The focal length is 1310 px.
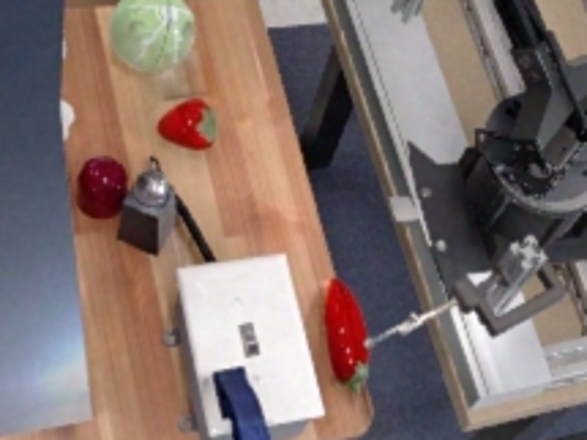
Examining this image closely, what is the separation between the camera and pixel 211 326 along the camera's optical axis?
35.66 inches

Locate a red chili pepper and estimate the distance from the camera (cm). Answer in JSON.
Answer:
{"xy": [350, 321], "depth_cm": 96.1}

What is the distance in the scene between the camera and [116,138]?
1.031 m

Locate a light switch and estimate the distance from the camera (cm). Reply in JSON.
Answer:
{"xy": [214, 296], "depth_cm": 91.6}

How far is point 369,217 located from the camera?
1648mm

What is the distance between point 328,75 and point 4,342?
80.0cm

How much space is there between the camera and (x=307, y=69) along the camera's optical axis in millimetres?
1732

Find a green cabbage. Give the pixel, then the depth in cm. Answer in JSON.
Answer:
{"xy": [135, 20], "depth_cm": 101.4}

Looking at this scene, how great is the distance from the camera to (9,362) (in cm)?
79.1

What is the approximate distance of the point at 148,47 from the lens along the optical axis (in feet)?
3.337

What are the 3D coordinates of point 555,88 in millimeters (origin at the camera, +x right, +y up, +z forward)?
(183, 92, 901)

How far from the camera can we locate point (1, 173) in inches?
23.11

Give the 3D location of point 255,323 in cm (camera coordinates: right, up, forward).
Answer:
(-2.6, -7.2, 91.1)

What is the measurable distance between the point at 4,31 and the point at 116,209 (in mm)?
500

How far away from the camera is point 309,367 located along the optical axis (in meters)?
0.903

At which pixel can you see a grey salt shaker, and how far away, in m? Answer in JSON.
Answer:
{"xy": [140, 209], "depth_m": 0.945}
